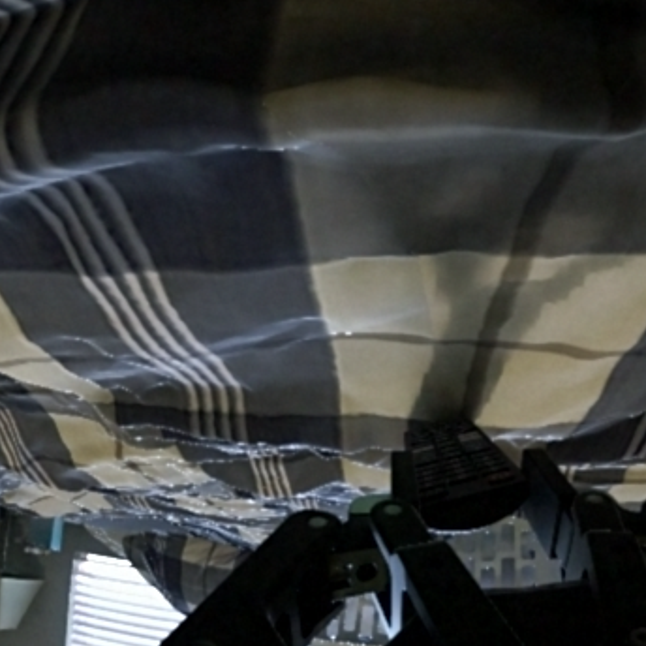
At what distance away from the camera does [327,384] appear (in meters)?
0.300

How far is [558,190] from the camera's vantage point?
0.147 meters

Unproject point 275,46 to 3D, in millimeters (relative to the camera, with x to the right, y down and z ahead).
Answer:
(-13, -66, 108)

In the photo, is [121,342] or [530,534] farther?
[530,534]

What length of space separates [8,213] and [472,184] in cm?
16.5

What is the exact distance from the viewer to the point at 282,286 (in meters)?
0.198

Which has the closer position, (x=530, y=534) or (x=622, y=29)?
(x=622, y=29)

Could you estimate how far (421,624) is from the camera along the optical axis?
0.079 meters

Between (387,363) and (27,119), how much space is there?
0.214m

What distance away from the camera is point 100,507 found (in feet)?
2.770

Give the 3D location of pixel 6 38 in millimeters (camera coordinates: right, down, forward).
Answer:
(-101, -89, 121)

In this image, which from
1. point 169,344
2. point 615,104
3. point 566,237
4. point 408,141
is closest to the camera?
point 615,104

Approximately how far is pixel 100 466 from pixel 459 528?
486 millimetres

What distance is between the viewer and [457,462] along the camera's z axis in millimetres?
189

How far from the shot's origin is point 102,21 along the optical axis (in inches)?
4.42

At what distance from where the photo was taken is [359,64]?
0.332 feet

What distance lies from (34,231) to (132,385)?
159mm

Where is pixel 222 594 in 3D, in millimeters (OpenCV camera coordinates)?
(-21, 51, 86)

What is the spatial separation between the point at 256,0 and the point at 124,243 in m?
0.102

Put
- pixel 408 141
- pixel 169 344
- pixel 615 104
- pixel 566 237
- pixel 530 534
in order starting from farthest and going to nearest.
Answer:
pixel 530 534, pixel 169 344, pixel 566 237, pixel 408 141, pixel 615 104

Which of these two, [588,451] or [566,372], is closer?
[566,372]

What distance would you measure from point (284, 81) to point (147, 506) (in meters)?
0.838

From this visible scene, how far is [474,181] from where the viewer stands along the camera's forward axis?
5.81 inches
